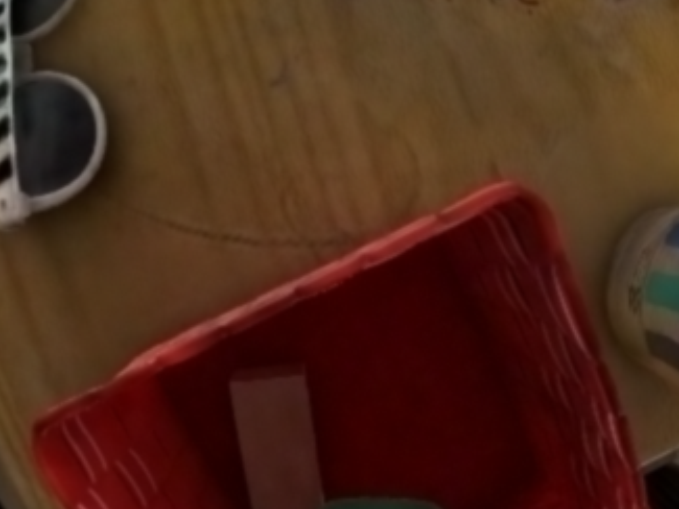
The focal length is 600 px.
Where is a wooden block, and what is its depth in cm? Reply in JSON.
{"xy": [270, 464], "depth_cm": 19.6}
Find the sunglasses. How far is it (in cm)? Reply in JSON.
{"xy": [28, 3], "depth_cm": 18.1}
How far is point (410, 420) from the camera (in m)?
0.216
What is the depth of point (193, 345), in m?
0.123
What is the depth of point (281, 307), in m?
0.123
